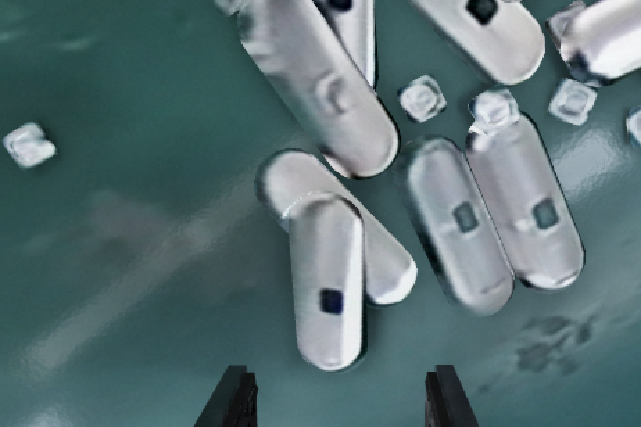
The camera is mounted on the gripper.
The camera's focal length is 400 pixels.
With the gripper as reference, the small rounded square at 573,104 sits to the right.
The approach depth from the fingertips to the small rounded square at 573,104 is about 22 mm.
The oval cover at 322,330 sits 22 mm from the gripper's fingertips.
